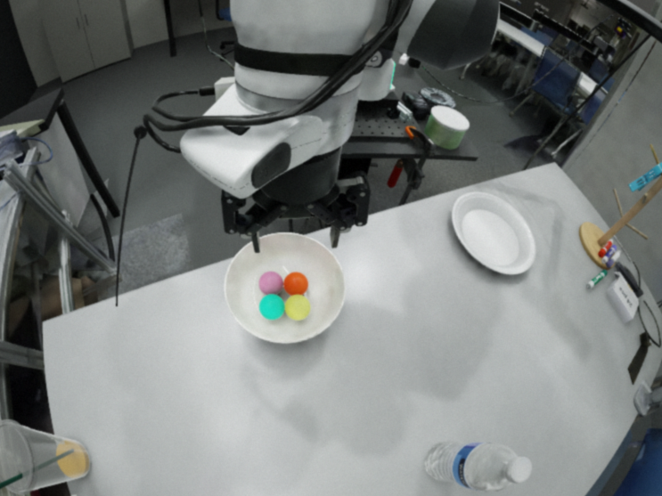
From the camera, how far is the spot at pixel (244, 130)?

17.0 centimeters

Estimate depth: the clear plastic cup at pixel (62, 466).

22.5 centimeters

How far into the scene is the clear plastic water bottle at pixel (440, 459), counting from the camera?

33.1 centimeters

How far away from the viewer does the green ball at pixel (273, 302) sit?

44.4 centimeters

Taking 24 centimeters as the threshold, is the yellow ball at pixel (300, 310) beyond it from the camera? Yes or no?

yes

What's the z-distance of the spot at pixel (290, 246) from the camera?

49.9 centimeters

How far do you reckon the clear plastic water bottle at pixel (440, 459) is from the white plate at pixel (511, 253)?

47.2 centimeters

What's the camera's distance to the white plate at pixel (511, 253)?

61.5 centimeters

